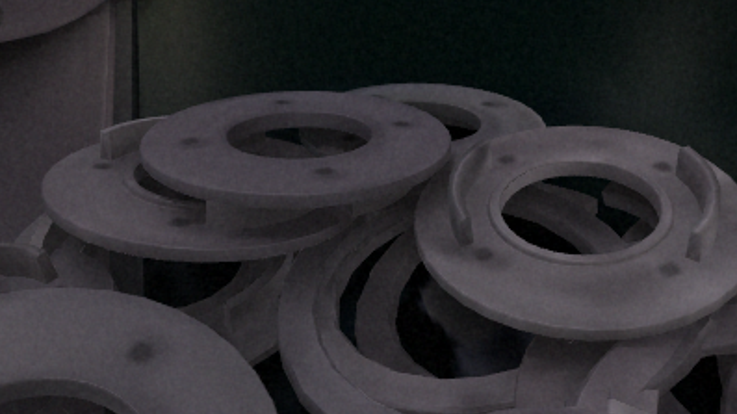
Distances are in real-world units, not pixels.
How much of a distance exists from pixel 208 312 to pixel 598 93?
4.14 inches

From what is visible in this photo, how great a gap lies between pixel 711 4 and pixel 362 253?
0.15m

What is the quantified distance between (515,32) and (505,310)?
0.390 ft

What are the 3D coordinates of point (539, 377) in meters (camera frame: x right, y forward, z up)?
(0.020, 0.085, -0.020)

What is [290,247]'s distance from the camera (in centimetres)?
9.5

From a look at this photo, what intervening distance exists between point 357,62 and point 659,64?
0.07 m

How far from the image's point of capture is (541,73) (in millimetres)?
170

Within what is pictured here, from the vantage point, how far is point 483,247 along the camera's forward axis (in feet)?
0.31

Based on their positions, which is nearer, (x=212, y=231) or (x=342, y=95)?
(x=212, y=231)

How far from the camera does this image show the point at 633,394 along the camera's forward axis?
7.9 centimetres

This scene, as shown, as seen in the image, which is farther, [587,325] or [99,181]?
[99,181]

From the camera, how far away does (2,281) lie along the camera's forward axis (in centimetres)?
10.4

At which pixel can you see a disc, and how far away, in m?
(212,129), 0.111 m

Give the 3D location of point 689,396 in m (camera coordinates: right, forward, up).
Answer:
(0.046, 0.101, -0.027)

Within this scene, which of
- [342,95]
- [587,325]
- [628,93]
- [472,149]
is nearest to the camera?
[587,325]

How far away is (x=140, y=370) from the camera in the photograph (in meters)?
0.08

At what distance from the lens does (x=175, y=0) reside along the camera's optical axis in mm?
196

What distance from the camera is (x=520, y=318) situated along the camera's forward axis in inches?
3.29
